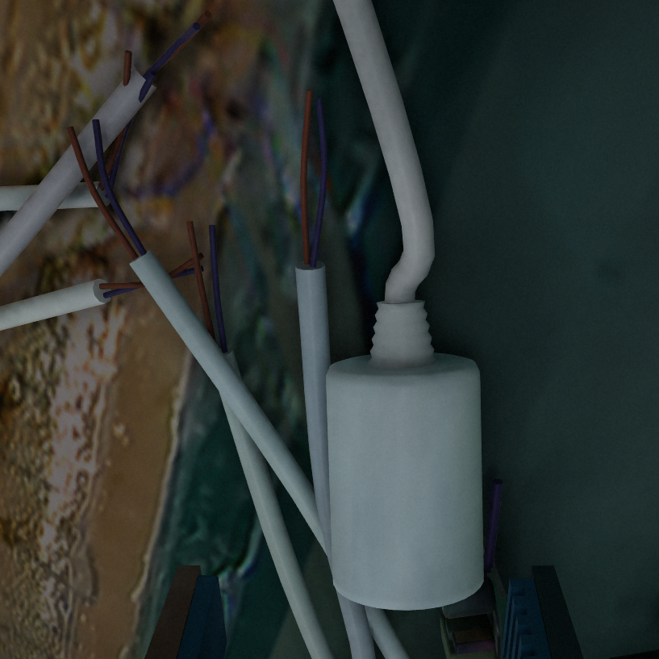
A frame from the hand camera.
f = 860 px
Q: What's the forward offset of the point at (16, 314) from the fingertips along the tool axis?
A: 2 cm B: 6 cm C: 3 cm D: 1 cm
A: B
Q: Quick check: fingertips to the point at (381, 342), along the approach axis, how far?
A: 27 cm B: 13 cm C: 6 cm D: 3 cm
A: D
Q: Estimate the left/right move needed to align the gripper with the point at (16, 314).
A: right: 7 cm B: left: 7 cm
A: B
